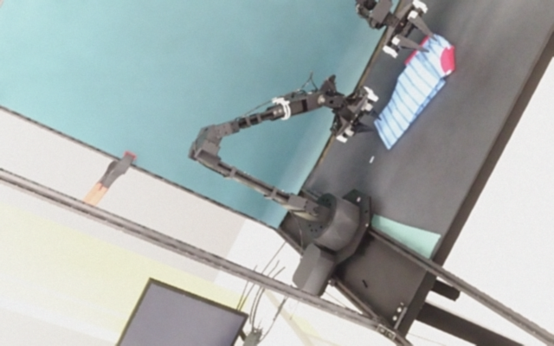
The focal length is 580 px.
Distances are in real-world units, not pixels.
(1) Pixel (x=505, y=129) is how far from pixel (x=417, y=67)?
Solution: The actual distance between pixel (x=417, y=67) and pixel (x=505, y=129) is close to 0.38 meters.
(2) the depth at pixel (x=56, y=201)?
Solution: The z-distance from the camera to pixel (x=56, y=201) is 0.92 meters.
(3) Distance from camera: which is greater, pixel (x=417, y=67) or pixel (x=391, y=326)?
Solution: Looking at pixel (x=417, y=67) and pixel (x=391, y=326), the one further back is pixel (x=417, y=67).
